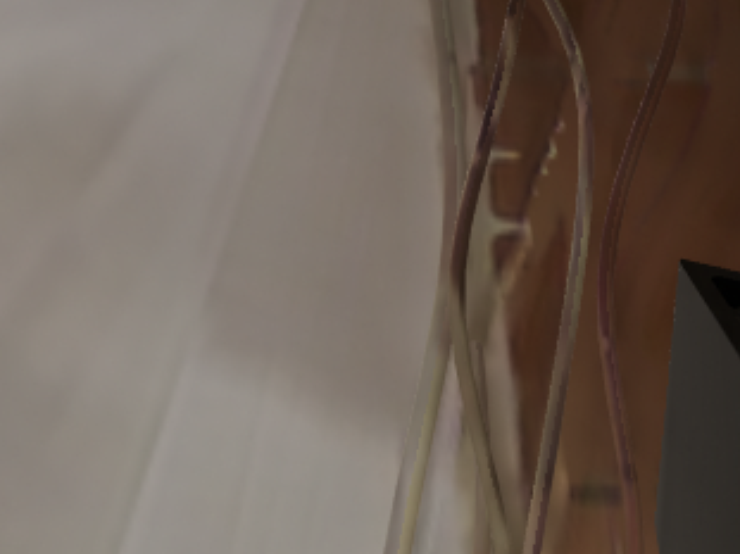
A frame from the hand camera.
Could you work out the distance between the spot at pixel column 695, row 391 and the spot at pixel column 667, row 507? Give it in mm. The straight-line distance between the spot at pixel column 695, row 391 and the spot at pixel column 667, row 507 is 13 mm.
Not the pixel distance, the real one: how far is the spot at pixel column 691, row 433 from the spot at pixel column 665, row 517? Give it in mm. The real-world distance between the spot at pixel column 691, row 433 and the spot at pixel column 665, row 517 is approximately 11 mm.
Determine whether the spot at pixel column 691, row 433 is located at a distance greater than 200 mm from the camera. No.
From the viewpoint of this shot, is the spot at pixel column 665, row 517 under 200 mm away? Yes.
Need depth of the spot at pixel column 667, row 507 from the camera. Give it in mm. By my estimate, the spot at pixel column 667, row 507 is 129 mm from the camera.
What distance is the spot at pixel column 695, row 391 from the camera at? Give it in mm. The spot at pixel column 695, row 391 lies at roughly 120 mm from the camera.
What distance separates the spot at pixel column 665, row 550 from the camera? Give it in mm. Measured from the camera, the spot at pixel column 665, row 550 is 130 mm away.
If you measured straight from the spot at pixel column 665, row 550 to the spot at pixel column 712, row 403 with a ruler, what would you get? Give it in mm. From the spot at pixel column 665, row 550 to the spot at pixel column 712, row 403 it is 19 mm.
